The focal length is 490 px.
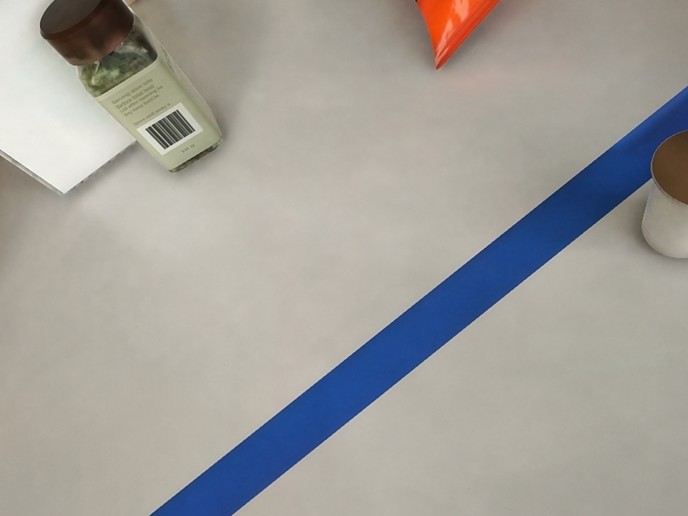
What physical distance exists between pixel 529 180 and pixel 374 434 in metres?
0.140

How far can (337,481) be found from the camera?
0.683 feet

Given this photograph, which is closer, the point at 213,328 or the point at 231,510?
the point at 231,510

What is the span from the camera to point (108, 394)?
26.4 cm

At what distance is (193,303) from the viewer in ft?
0.893

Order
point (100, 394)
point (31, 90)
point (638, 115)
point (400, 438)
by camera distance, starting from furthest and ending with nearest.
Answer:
point (31, 90), point (100, 394), point (638, 115), point (400, 438)

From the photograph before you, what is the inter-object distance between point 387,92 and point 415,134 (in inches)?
1.60

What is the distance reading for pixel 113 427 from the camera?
254mm

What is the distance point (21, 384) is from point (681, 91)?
0.386 m

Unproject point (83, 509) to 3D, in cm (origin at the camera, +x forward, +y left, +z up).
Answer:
(23.9, 12.6, -12.1)

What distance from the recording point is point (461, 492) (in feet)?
0.631

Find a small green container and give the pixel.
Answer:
(149, 82)

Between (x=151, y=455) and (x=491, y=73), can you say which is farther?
(x=491, y=73)

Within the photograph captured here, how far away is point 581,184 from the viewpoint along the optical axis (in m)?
0.230

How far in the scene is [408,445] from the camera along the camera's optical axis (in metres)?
0.205

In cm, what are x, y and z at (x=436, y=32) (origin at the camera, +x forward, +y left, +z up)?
(27.8, -5.3, 12.9)

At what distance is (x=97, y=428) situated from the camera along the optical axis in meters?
0.256

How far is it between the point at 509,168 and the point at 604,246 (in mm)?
59
